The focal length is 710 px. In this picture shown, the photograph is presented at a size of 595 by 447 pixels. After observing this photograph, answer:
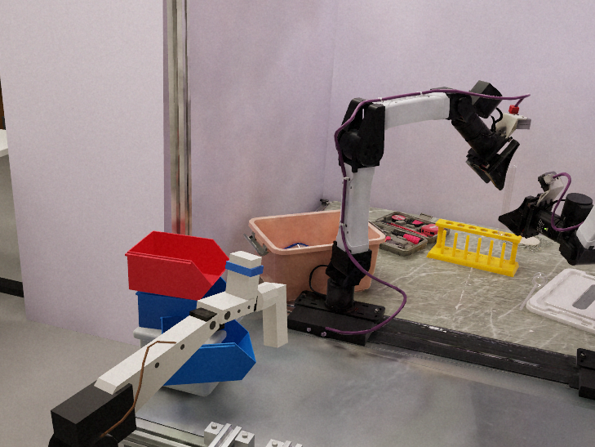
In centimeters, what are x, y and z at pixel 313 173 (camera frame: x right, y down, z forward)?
(4.9, -15.6, 222.5)

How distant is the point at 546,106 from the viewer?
203.0 cm

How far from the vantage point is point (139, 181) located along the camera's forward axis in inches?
102.49

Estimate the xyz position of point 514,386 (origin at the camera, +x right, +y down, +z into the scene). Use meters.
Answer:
(0.425, 0.319, 1.381)

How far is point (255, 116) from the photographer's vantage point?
1.713 metres

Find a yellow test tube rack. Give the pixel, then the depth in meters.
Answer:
[446,252], 1.955 meters

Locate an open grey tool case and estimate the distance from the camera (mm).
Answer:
(394, 248), 1950 mm

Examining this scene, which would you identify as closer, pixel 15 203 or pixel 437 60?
pixel 437 60

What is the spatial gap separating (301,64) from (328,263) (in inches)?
23.84

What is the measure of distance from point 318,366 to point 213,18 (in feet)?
2.388

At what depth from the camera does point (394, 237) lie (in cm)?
204.7

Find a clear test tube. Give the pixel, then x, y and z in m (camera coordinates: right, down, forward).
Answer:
[504, 208], at (0.507, -0.036, 1.729)

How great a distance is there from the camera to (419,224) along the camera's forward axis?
83.75 inches

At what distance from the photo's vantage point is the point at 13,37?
257.8cm

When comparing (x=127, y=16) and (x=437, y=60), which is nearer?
(x=437, y=60)

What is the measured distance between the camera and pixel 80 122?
2.603 m

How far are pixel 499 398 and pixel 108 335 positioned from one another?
194.3cm

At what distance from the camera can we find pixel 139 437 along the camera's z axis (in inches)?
47.88

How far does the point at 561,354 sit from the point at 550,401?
19.8cm

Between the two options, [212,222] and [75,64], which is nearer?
[212,222]
